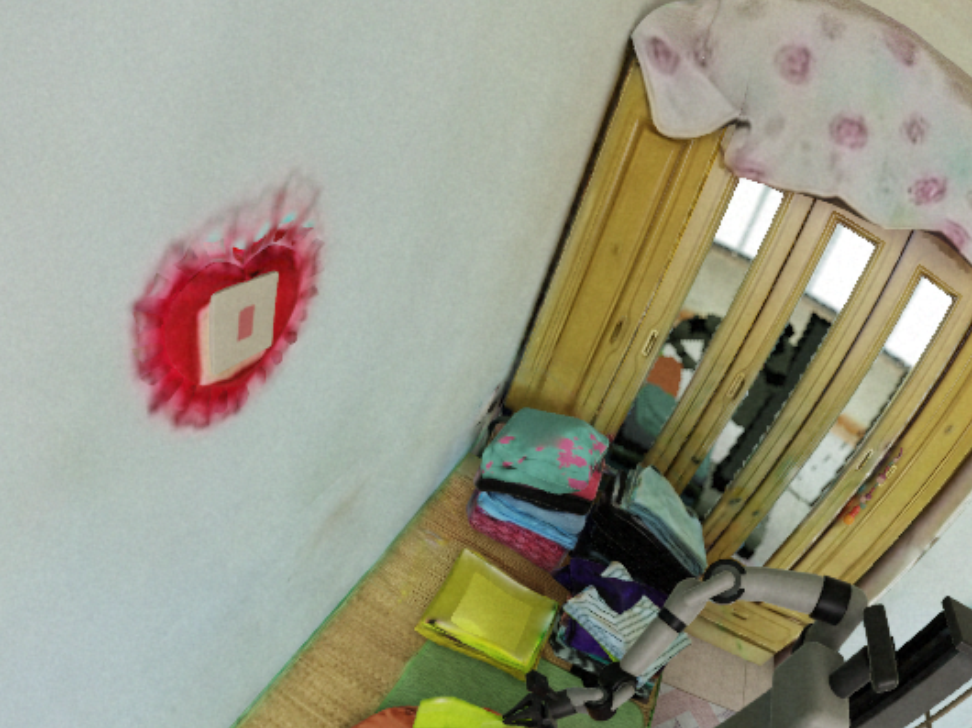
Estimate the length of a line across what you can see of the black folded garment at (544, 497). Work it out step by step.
True size: about 33.8 cm
Endpoints: (473, 476), (588, 510)
Size in the image = sqrt((588 - 473)^2 + (510 - 476)^2) = 120 px
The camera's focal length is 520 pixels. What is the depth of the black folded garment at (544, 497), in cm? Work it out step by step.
Depth = focal length * true size / size in the image = 520 * 33.8 / 120 = 146.5 cm
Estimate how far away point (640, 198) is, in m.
1.310
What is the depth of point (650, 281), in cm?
139.6
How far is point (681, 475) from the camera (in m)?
1.651
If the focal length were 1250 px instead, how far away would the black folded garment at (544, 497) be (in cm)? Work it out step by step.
Depth = focal length * true size / size in the image = 1250 * 33.8 / 120 = 352.1 cm
